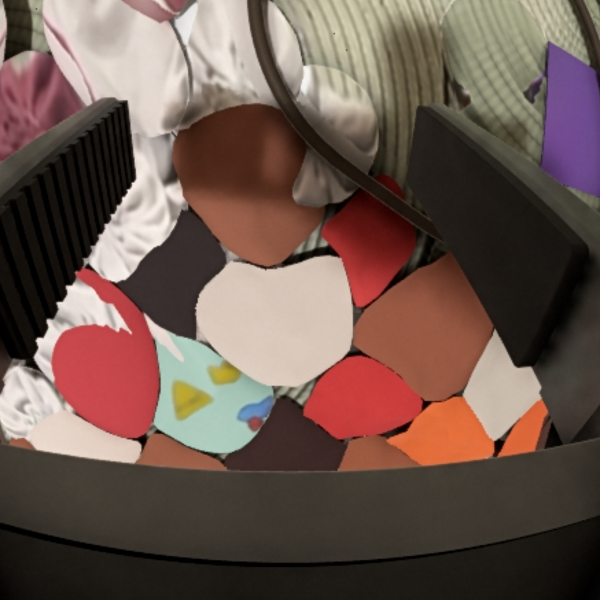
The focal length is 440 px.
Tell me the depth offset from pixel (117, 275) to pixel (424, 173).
Around -7.1 cm, I think.
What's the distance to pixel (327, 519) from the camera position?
It's roughly 2.0 cm from the lens.
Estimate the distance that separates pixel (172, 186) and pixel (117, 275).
Around 4.3 cm, point to point.
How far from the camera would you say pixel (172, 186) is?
15.3 cm from the camera.
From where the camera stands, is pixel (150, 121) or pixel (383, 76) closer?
Pixel (150, 121), by the look of it.
